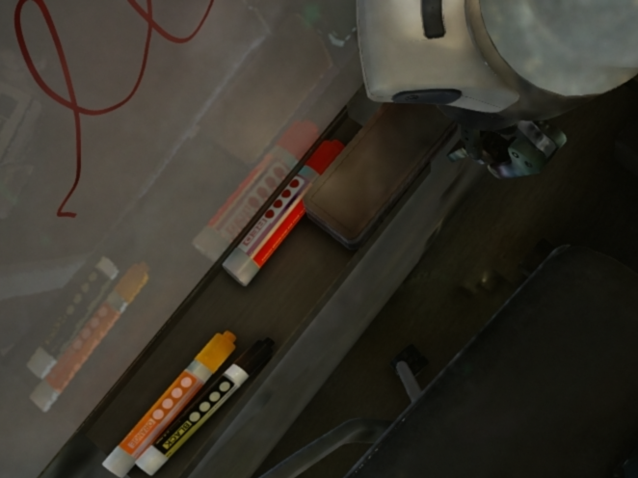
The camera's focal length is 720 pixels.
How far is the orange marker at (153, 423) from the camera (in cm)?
47.7
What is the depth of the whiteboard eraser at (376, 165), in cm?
52.3
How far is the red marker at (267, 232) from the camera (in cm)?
53.2
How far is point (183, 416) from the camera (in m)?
0.493
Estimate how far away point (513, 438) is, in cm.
62.2
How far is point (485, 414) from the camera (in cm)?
62.6
